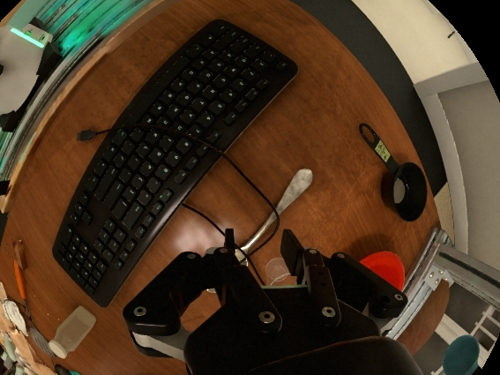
**Estimate the gripper-frame move that brings the fingertips to the black measuring cup at <409, 202>.**
Right: 0.267 meters, up: 0.016 meters, forward: 0.076 meters.

**Estimate how much forward motion is left before the fingertips draw even with the black keyboard at <94, 252>.**
0.066 meters.

**Side of the black keyboard at <94, 252> with respect to the end effector: left or right?**
Left.

**What left/right and up/down correction puts the point at <351, 246> dead ahead of the jaws?**
Right: 0.159 meters, down: 0.057 meters.

**Determine if the end effector, advanced 0.12 meters along its pointing direction, would still be short of the point at <345, 221>.**
No.

**the move, not forward, that aims the claw at the point at <237, 99>?**
Left: 0.012 meters, up: 0.128 meters.

